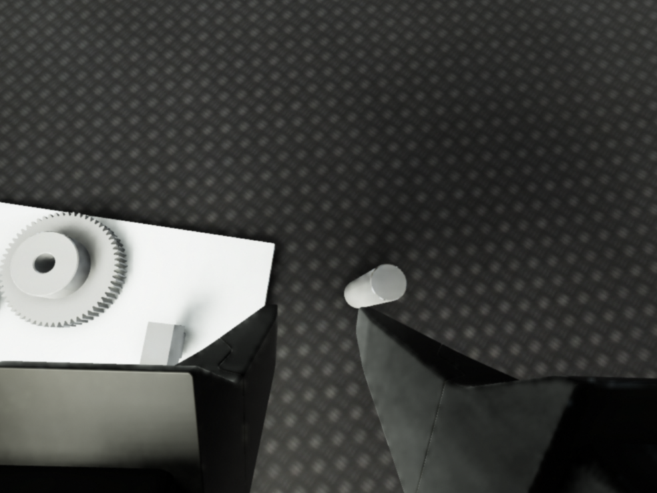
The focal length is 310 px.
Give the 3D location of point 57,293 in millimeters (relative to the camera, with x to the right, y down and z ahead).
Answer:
(-135, 23, 136)

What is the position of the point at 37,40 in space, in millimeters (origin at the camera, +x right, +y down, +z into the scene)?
(-200, -140, 202)

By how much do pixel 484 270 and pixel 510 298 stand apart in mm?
21

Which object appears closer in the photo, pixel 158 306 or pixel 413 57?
pixel 158 306

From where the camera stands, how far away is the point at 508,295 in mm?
196

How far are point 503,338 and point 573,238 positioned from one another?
0.260 feet

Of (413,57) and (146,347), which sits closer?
(146,347)

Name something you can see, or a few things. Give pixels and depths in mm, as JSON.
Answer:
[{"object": "grey peg", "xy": [360, 291], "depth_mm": 149}, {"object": "large grey gear", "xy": [60, 292], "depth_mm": 137}]

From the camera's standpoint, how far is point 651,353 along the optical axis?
19.8 centimetres

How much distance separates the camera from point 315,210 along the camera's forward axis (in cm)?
19.4

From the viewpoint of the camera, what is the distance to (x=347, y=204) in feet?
0.651

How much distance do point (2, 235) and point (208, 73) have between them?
0.160m

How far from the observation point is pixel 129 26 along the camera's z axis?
0.703ft

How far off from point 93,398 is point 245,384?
2.9 centimetres

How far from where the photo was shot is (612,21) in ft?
0.879

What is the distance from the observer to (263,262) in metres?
0.174

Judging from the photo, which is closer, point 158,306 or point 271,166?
point 158,306

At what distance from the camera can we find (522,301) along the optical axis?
0.643ft
